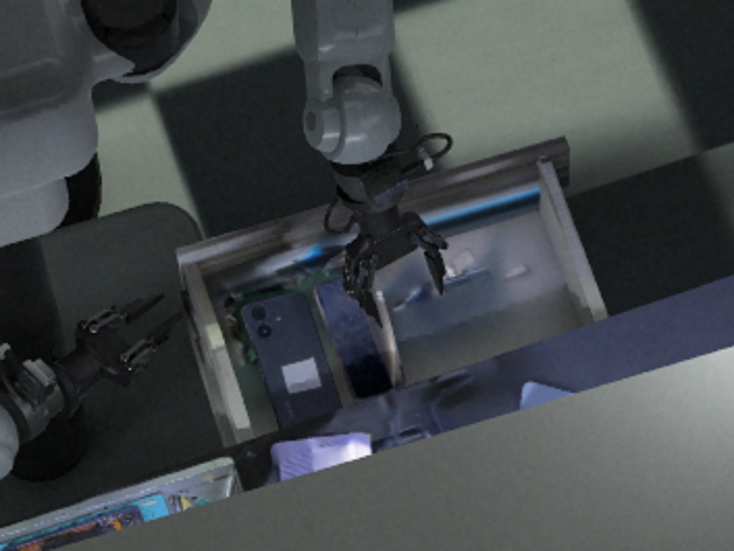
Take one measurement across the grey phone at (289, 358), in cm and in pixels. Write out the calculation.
Actual size ≈ 7.8 cm
Opposite edges: (260, 368), (323, 347)
Size in the image = √((323 − 260)² + (368 − 347)²) = 66 px
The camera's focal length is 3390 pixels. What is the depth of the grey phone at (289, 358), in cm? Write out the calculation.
Depth = focal length × actual size / size in the image = 3390 × 7.8 / 66 = 400.6 cm
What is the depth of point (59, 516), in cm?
377.3
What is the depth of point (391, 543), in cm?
329.3
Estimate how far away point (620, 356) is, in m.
3.852
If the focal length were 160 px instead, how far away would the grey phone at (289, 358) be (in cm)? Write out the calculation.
Depth = focal length × actual size / size in the image = 160 × 7.8 / 66 = 18.9 cm
